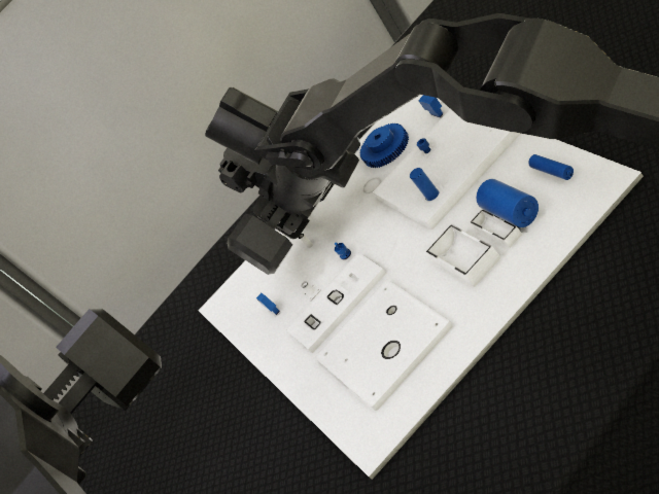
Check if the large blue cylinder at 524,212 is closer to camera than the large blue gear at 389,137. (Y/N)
Y
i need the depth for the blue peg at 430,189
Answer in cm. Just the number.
109.1
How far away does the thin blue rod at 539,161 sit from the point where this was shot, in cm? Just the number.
104.2
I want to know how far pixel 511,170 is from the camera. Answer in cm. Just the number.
107.9
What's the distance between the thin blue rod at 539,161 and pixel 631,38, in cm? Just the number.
19.3
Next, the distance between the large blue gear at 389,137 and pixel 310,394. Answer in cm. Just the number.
33.6
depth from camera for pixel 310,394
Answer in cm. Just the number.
103.9
